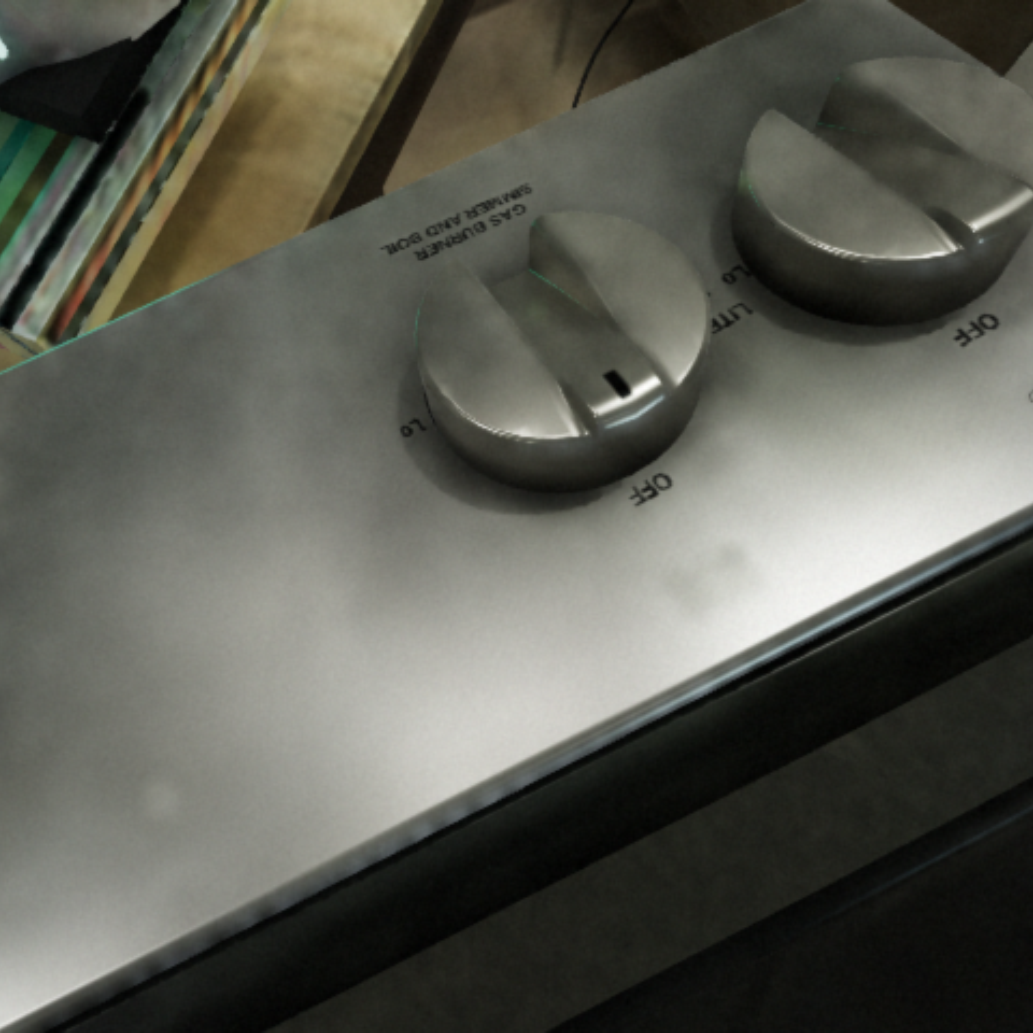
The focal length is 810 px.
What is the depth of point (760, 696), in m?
0.13
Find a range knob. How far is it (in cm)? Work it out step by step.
Location: (631, 323)
Edge pixels: (435, 417), (705, 288)
Span in pixels = √((705 − 435)² + (417 − 288)²) = 299 px
True span ≈ 5.2 cm
Depth = focal length × true span ÷ span in pixels = 810 × 5.2 ÷ 299 = 14.1 cm
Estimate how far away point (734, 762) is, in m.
0.13
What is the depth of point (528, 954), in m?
0.10
